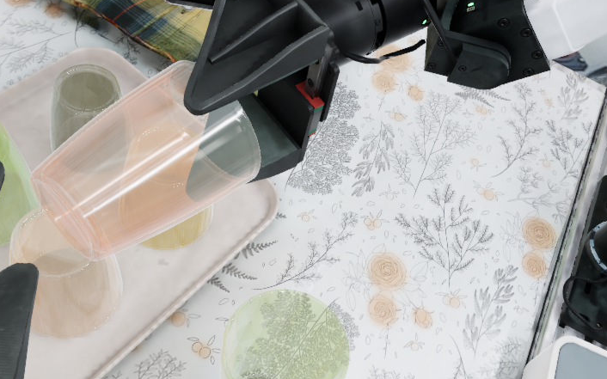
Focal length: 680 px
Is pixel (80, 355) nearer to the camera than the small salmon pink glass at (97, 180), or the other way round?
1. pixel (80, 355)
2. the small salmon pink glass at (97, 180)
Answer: 2.
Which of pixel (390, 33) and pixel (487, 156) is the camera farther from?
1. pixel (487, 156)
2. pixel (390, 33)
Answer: 1.
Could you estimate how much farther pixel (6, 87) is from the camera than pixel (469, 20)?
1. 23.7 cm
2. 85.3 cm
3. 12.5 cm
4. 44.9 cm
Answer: 1.
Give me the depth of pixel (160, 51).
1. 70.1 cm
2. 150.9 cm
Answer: 1.
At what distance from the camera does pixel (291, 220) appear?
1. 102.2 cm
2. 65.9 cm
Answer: 2.
